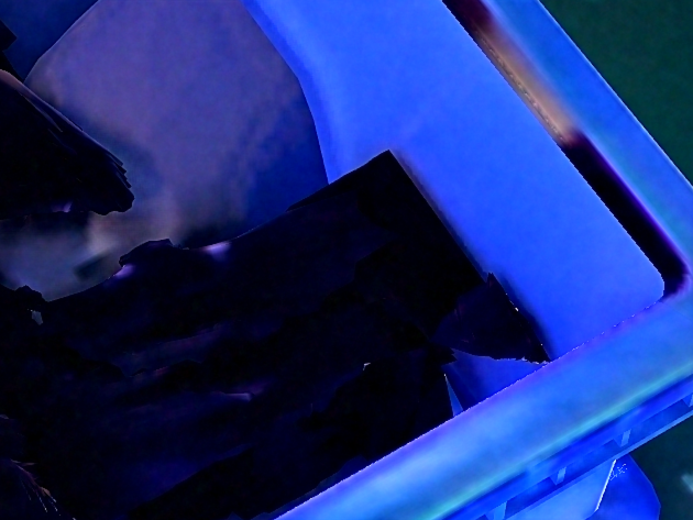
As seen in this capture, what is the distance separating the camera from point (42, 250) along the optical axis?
2.077 ft

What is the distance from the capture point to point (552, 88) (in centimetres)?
54.6

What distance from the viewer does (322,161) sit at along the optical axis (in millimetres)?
672

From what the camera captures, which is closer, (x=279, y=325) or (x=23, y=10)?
(x=279, y=325)

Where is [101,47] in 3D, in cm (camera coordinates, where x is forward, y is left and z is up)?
(66.2, 6.8, 5.9)

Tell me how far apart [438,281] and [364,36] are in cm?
6.6

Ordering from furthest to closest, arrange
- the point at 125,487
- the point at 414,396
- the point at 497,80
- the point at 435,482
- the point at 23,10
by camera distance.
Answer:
the point at 23,10
the point at 414,396
the point at 125,487
the point at 497,80
the point at 435,482

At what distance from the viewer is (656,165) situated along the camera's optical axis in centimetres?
53.6

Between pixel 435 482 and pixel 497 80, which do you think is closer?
pixel 435 482

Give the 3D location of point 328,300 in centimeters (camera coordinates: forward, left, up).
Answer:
(61.5, 0.5, -1.0)

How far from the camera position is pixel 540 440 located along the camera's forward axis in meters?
0.501

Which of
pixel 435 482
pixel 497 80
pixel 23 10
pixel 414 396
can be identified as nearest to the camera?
pixel 435 482

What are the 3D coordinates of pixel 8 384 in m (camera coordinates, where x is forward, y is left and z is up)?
(0.618, 0.088, -0.032)

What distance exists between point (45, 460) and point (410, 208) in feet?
0.376

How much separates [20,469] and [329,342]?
85mm

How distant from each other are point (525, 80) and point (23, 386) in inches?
6.35

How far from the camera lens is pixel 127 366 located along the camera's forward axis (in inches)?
23.94

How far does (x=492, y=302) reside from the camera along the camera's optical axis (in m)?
0.600

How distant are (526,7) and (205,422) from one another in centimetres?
13.4

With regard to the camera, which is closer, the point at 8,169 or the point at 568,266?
the point at 568,266

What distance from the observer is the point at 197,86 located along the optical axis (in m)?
0.656

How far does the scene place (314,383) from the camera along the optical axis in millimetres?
608
